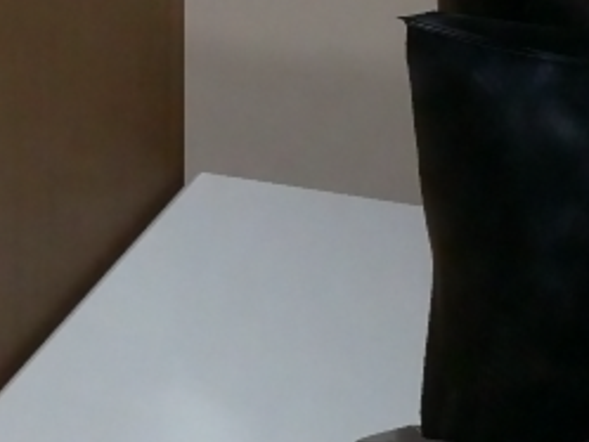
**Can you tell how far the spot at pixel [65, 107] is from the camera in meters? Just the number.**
1.44

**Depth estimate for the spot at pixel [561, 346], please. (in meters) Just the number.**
0.64

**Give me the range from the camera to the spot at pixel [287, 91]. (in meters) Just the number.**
1.50

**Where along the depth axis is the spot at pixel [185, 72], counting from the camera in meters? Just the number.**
1.51

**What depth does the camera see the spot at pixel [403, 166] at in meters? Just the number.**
1.50

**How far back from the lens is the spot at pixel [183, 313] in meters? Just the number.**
1.45

